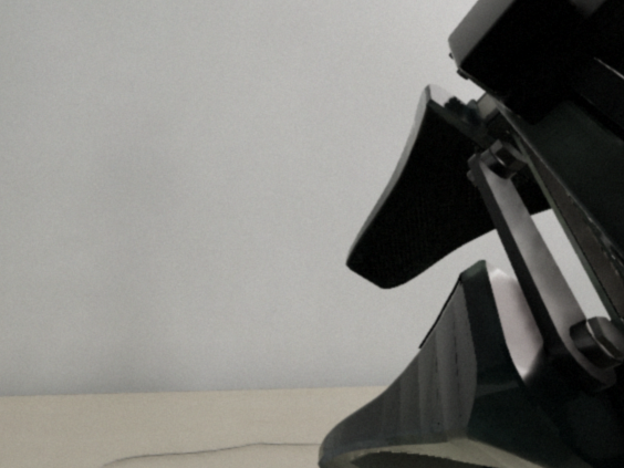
Query: depth of the point at [245, 331]
Tell me briefly.
Result: Maybe 640 millimetres.
Query: Give the depth of the point at [159, 313] relative to the camera. Tell me briefly.
Result: 603 millimetres, roughly.
Query: I'd like to know the distance between the point at [588, 426] and the point at [408, 197]. Tell me briefly.
Result: About 98 millimetres, straight-line.
Query: Depth reading at the point at [408, 197]? Tell me briefly.
Result: Maybe 141 millimetres.
Query: is the camera less than 1000 millimetres away from the point at [206, 31]
(yes/no)
Result: Yes.
Query: Can you measure the point at [159, 313] to the point at [245, 331]? Tell me briefly.
Result: Estimated: 137 millimetres.
